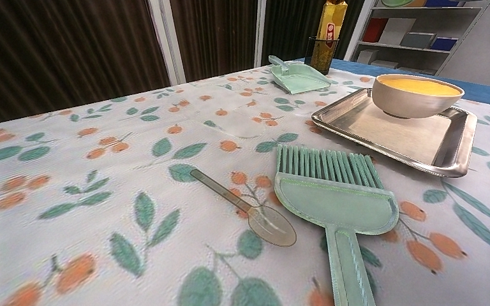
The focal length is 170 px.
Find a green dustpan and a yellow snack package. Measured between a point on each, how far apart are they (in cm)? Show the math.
Green dustpan: pixel (305, 76), depth ≈ 48.3 cm
Yellow snack package: pixel (332, 16), depth ≈ 43.2 cm
Offset in the image plane ≈ 14.0 cm
Depth offset = 48.3 - 43.2 = 5.1 cm
Distance = √(offset in the image plane² + depth offset²) = √(14.0² + 5.1²) = 14.9 cm
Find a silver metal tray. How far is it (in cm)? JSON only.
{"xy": [436, 152], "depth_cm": 22.7}
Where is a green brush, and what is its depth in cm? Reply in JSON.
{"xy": [338, 220], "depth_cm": 14.8}
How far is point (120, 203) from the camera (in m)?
0.165
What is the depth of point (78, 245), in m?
0.135
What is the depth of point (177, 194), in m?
0.173
